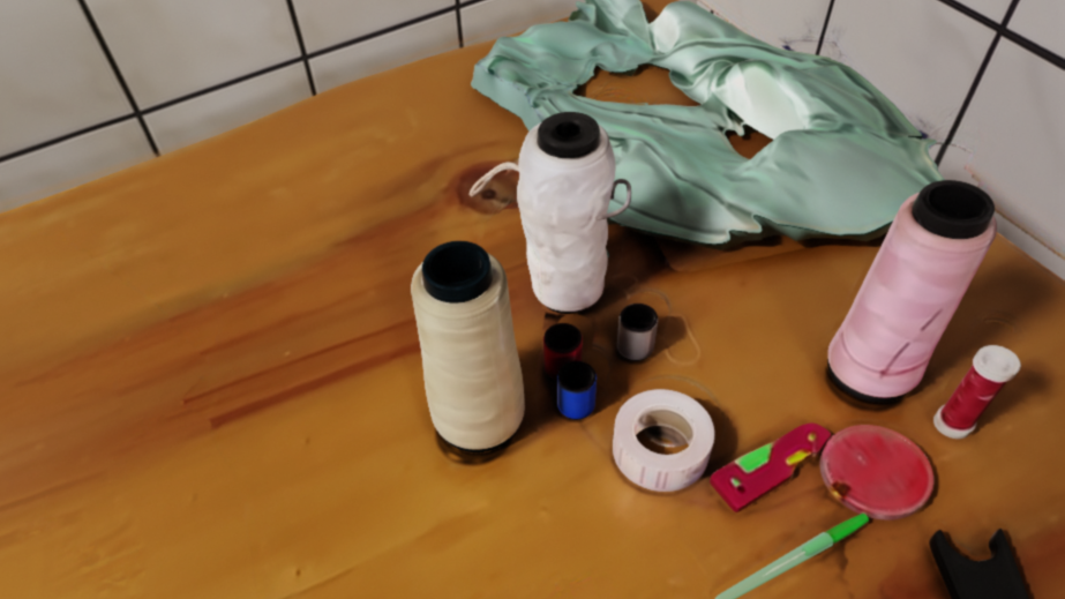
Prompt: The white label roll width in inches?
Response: 2.0

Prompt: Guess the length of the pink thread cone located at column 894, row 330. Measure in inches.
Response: 5.1

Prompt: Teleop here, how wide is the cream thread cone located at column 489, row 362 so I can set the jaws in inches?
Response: 1.9

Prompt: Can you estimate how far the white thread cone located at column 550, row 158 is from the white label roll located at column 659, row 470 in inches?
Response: 6.9

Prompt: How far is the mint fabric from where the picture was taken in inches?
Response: 21.9

